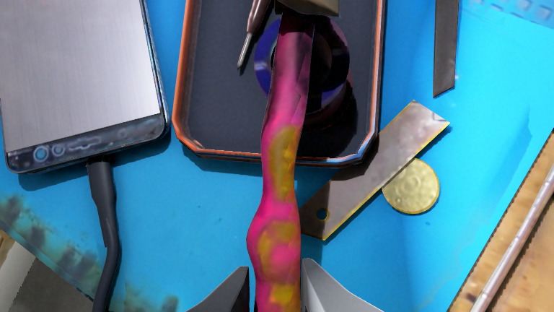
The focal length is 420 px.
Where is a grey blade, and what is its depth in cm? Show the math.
Position in the image: (407, 124)
Edge pixels: (303, 233), (431, 111)
Span in pixels = √((431 − 303)² + (233 − 111)²) = 177 px
Actual span ≈ 7.6 cm
Distance = focal length × actual span ÷ span in pixels = 420 × 7.6 ÷ 177 = 18.0 cm
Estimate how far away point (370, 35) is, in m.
0.187
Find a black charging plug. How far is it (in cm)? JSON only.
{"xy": [101, 198], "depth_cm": 19.2}
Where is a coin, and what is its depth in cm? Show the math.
Position in the image: (422, 193)
Edge pixels: (394, 207), (434, 170)
Span in pixels = √((434 − 394)² + (207 − 170)²) = 54 px
Actual span ≈ 2.3 cm
Distance = focal length × actual span ÷ span in pixels = 420 × 2.3 ÷ 54 = 17.9 cm
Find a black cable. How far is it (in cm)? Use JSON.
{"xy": [115, 246], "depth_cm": 18.9}
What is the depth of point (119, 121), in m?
0.191
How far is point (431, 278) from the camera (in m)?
0.173
